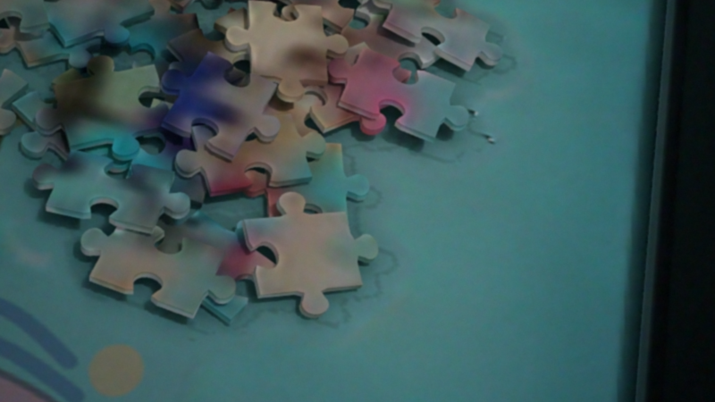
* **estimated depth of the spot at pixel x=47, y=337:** 27.1 centimetres.
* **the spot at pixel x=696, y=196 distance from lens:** 29.5 centimetres.
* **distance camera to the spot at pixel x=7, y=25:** 30.8 centimetres.
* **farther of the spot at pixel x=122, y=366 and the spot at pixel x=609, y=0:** The spot at pixel x=609, y=0.
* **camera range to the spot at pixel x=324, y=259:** 28.3 centimetres.
